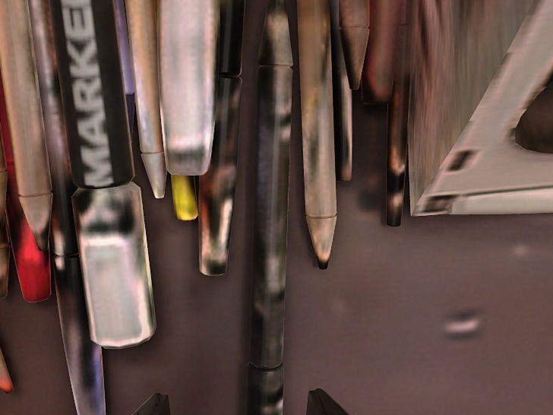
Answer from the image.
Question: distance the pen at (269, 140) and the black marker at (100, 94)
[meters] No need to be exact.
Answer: 0.04 m

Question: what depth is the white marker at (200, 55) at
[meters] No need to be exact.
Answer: 0.17 m

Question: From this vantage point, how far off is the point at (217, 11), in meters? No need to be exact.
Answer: 0.17 m

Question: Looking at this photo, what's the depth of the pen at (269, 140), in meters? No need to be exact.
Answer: 0.18 m

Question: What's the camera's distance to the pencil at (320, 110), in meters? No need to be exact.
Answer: 0.18 m

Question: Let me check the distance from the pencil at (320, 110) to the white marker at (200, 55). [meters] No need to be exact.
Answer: 0.03 m

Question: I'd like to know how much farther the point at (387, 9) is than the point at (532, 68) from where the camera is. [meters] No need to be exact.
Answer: 0.06 m

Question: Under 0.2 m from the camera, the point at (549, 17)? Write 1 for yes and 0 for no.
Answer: 1

